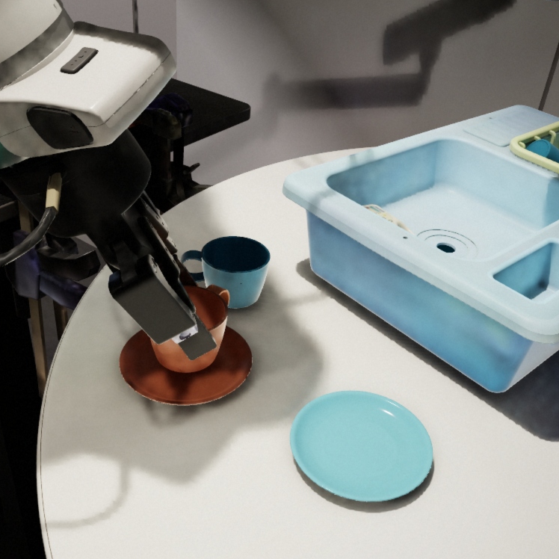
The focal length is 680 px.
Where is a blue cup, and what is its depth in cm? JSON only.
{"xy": [235, 254], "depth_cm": 60.4}
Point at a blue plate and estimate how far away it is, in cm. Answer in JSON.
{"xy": [394, 462], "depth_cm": 45.5}
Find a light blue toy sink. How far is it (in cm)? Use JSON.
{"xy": [492, 211], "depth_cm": 69.6}
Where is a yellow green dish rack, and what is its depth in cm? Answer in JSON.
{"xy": [516, 143], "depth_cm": 68.3}
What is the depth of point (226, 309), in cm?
49.0
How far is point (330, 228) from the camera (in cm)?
57.6
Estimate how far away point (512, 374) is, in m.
0.503
